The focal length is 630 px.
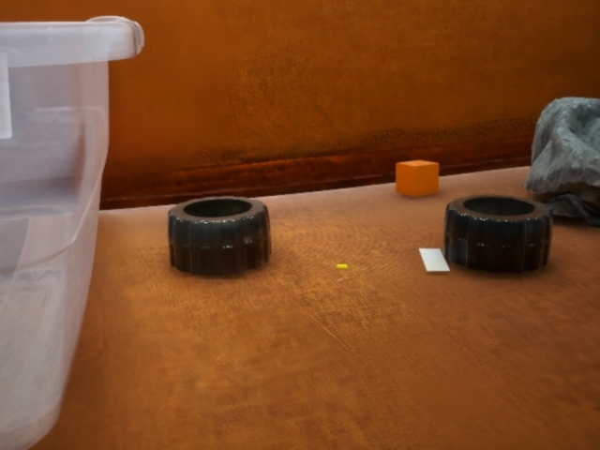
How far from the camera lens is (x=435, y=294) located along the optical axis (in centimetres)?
32.5

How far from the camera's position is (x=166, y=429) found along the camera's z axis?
0.223 meters

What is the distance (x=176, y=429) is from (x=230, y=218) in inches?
5.85

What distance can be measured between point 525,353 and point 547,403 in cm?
3.6

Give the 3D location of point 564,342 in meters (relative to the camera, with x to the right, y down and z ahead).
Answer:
(0.115, 0.051, 0.274)

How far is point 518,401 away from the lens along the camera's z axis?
0.233m

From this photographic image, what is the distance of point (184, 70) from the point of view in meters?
0.521

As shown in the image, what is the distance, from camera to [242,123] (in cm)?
54.0

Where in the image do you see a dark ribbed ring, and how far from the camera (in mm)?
[217,223], 345 mm

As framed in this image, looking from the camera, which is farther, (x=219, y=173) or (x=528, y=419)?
(x=219, y=173)

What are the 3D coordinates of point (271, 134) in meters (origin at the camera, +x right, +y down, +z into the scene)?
(-0.025, -0.079, 0.549)

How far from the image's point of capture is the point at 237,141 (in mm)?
541

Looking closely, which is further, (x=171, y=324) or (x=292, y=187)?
(x=292, y=187)

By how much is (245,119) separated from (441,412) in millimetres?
363

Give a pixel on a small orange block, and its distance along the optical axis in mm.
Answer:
[425, 176], 514 mm

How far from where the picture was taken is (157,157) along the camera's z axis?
0.524m

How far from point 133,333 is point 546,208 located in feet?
0.773

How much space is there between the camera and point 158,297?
33.8 cm

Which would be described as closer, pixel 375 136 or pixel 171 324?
pixel 171 324

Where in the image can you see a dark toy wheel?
(500,223)
